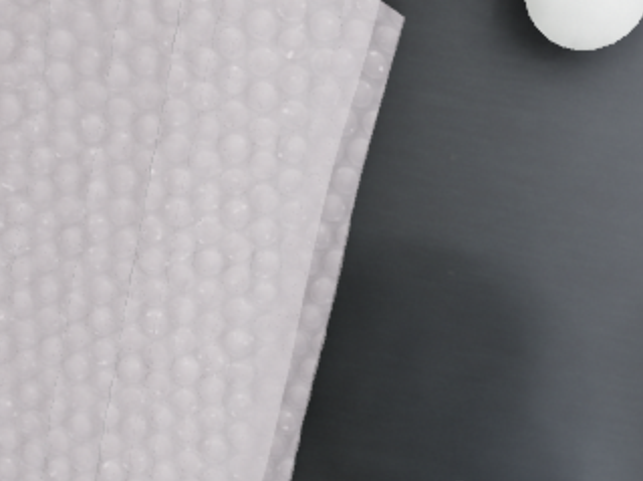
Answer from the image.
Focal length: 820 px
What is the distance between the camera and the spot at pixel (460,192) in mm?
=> 284
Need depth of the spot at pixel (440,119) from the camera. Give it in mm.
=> 281
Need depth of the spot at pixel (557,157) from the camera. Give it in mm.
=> 276
